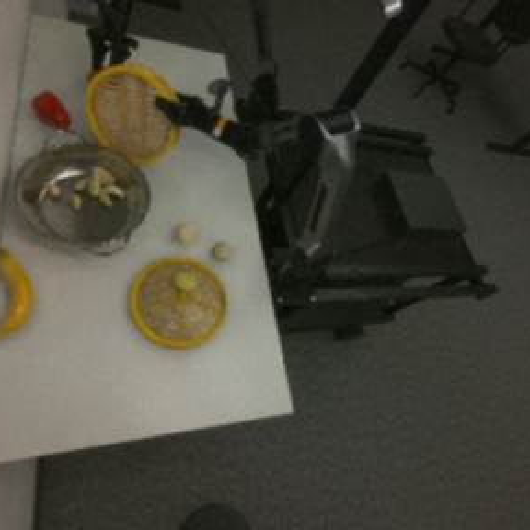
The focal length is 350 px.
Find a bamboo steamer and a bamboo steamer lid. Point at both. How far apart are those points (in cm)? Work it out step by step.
Bamboo steamer: pixel (153, 76), depth ≈ 80.5 cm
Bamboo steamer lid: pixel (157, 317), depth ≈ 76.0 cm
Difference across the image ≈ 54.2 cm
Depth difference = 80.5 - 76.0 = 4.5 cm
Straight-line distance = √(difference across the image² + depth difference²) = √(54.2² + 4.5²) = 54.4 cm
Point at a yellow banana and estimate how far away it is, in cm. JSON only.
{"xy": [21, 313], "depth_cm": 67.1}
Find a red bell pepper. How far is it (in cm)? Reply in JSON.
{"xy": [57, 113], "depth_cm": 86.3}
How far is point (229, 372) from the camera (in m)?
0.786
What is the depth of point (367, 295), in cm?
99.8
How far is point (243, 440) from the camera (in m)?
1.443
